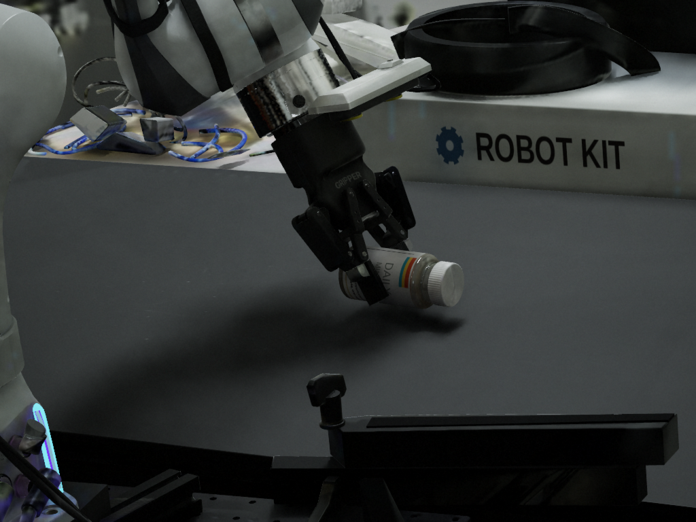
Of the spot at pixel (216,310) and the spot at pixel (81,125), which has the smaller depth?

spot at pixel (216,310)

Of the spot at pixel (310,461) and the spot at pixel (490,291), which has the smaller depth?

spot at pixel (310,461)

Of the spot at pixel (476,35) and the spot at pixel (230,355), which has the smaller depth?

spot at pixel (230,355)

